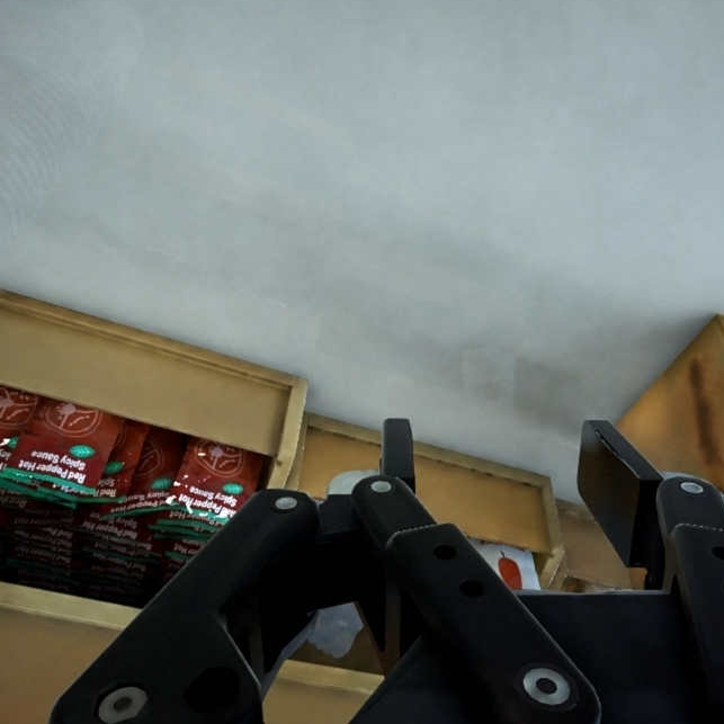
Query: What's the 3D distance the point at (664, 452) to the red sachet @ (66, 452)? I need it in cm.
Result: approx. 27.5 centimetres
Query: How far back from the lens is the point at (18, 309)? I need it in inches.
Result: approx. 11.7 inches
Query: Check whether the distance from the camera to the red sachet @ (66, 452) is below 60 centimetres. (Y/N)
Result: Y
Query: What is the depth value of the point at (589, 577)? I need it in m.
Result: approx. 0.369 metres
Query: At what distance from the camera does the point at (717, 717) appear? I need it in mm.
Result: approx. 69 millimetres
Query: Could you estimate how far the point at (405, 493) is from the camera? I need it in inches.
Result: approx. 4.7 inches
